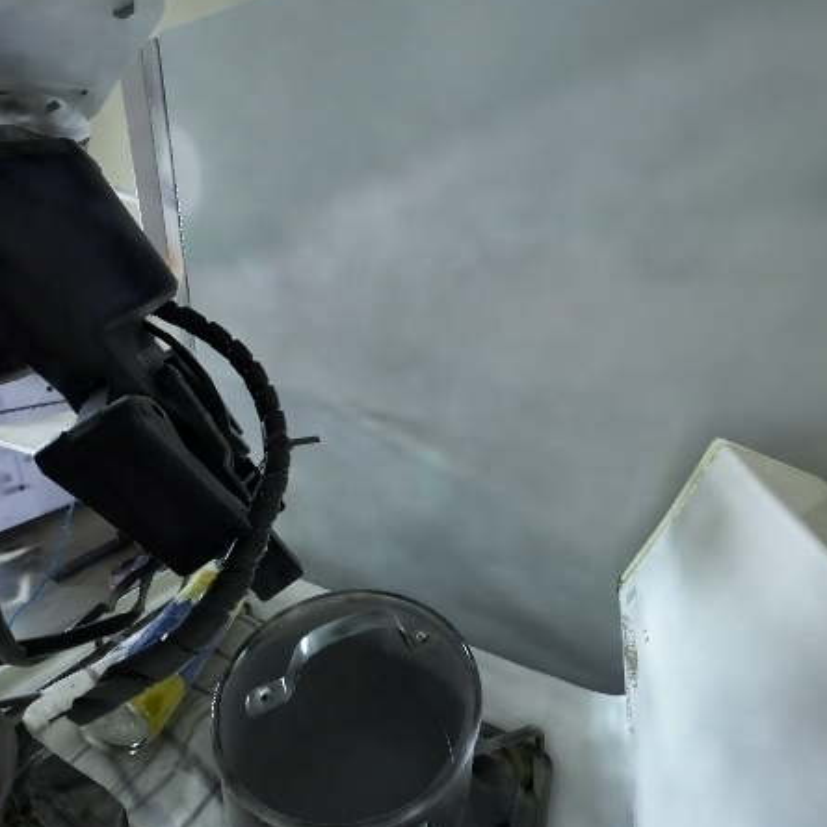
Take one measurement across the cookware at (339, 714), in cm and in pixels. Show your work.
Real span ≈ 15.7 cm
Endpoints: (210, 714), (481, 714)
Apparent span = 481 − 210 = 271 px
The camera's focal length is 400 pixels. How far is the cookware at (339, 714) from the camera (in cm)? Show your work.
Depth = focal length × real span ÷ apparent span = 400 × 15.7 ÷ 271 = 23.2 cm
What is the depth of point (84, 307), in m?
0.121
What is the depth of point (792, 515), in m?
0.177
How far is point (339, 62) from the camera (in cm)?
36.3
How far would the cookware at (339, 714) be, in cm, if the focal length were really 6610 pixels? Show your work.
Depth = focal length × real span ÷ apparent span = 6610 × 15.7 ÷ 271 = 382.9 cm
